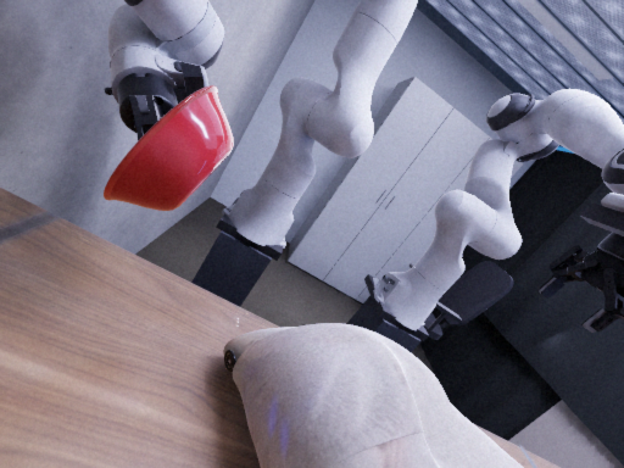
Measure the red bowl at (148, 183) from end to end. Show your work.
Physical size ≈ 13.0 cm
Opposite edges: (129, 202), (222, 109)
Apparent size = √((222 − 129)² + (202 − 109)²) = 132 px
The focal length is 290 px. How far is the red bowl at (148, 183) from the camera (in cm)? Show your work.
Distance = focal length × physical size ÷ apparent size = 290 × 13.0 ÷ 132 = 28.6 cm
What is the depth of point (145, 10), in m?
0.39
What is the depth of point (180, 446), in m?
0.29
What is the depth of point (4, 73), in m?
0.49
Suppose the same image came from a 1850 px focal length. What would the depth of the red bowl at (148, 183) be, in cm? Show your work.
Distance = focal length × physical size ÷ apparent size = 1850 × 13.0 ÷ 132 = 182.2 cm
